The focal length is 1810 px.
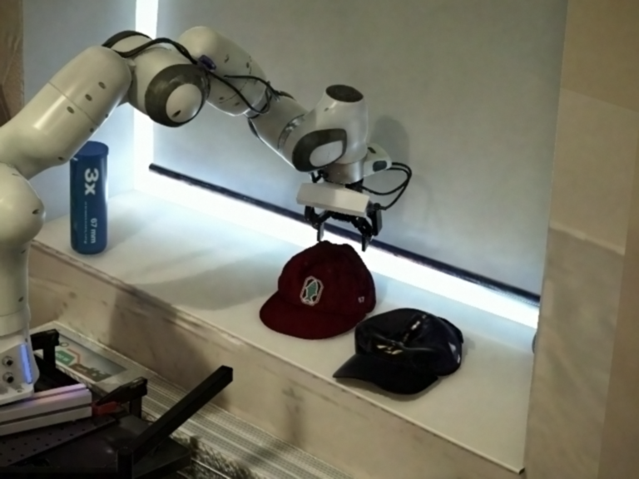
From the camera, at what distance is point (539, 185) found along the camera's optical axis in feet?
10.793

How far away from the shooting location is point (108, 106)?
2901 millimetres

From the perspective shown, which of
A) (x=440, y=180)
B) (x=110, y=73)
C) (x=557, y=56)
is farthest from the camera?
(x=440, y=180)

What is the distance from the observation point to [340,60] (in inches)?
136.41

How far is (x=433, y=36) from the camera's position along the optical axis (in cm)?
331.9

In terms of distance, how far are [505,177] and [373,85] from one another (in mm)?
316

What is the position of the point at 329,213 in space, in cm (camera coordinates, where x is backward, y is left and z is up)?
(-343.0, -2.0, 5.0)

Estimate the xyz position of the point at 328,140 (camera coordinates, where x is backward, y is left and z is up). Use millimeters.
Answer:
(-3240, -16, 176)

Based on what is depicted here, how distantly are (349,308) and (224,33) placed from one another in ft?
2.148

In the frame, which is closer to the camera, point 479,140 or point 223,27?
point 479,140

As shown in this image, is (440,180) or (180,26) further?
(180,26)

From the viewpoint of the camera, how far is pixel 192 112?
2.939 meters

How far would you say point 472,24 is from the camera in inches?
128.43

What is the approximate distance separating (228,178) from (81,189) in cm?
36.5

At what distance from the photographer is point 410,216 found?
3.484 m

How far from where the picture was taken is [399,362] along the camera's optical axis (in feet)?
10.287

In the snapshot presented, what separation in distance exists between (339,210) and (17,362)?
2.231 feet

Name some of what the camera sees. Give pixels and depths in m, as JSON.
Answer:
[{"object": "navy cap", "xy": [393, 343], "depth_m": 3.189}, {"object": "blue cylinder", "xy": [94, 190], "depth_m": 3.504}, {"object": "red cap", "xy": [314, 277], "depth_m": 3.371}]
